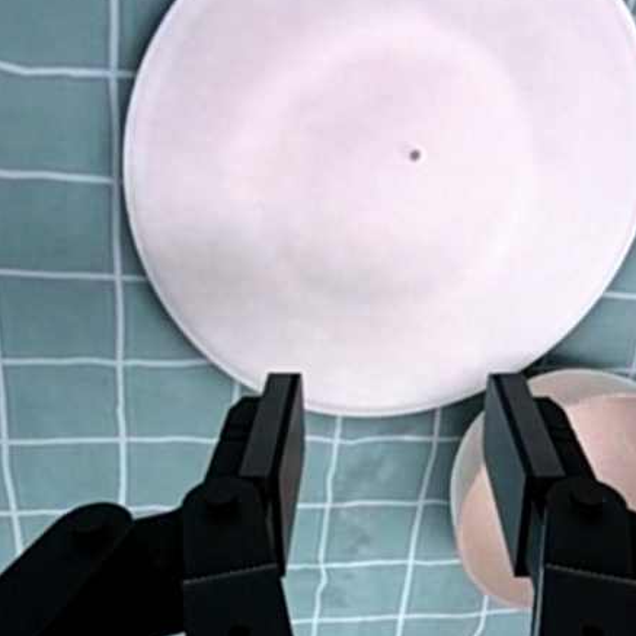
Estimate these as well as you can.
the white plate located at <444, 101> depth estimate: 276 millimeters
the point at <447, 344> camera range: 316 millimeters
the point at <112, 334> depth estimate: 305 millimeters
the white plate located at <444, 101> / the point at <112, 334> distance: 162 millimeters
